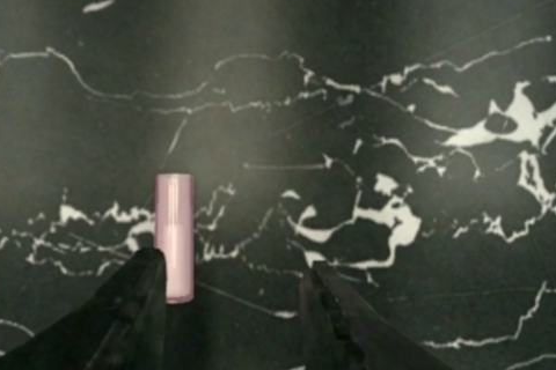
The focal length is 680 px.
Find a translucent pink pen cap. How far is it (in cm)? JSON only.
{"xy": [178, 208], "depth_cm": 20.9}
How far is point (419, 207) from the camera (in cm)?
22.1
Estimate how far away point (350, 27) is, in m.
0.218
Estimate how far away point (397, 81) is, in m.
0.219
